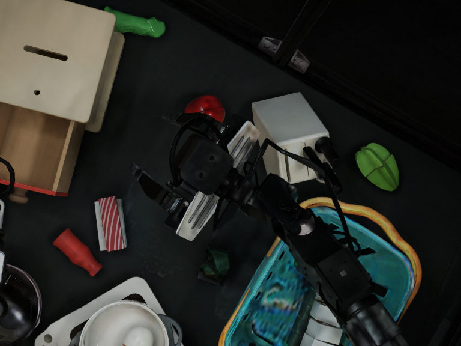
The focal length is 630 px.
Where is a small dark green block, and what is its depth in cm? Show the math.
Pixel: (214, 255)
Edge pixels: (210, 282), (220, 248)
Size in pixels = sqrt((220 - 210)**2 + (282 - 248)**2) = 35 px
Physical size ~ 5.3 cm
Distance from the camera = focal length * physical size / size in pixels = 630 * 5.3 / 35 = 95.4 cm
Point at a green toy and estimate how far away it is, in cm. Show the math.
Pixel: (373, 166)
Edge pixels: (360, 149), (398, 183)
Size in pixels = sqrt((398 - 360)**2 + (183 - 149)**2) = 51 px
Physical size ~ 7.6 cm
Distance from the camera = focal length * physical size / size in pixels = 630 * 7.6 / 51 = 93.9 cm
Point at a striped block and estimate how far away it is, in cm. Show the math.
Pixel: (112, 229)
Edge pixels: (107, 197), (115, 250)
Size in pixels = sqrt((115 - 107)**2 + (250 - 197)**2) = 54 px
Physical size ~ 7.6 cm
Distance from the camera = focal length * physical size / size in pixels = 630 * 7.6 / 54 = 88.7 cm
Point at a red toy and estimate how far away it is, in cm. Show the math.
Pixel: (86, 256)
Edge pixels: (59, 234), (97, 272)
Size in pixels = sqrt((97 - 59)**2 + (272 - 234)**2) = 54 px
Physical size ~ 7.4 cm
Distance from the camera = focal length * physical size / size in pixels = 630 * 7.4 / 54 = 86.3 cm
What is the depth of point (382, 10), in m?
0.652
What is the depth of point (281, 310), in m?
0.926
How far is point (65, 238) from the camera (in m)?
0.883
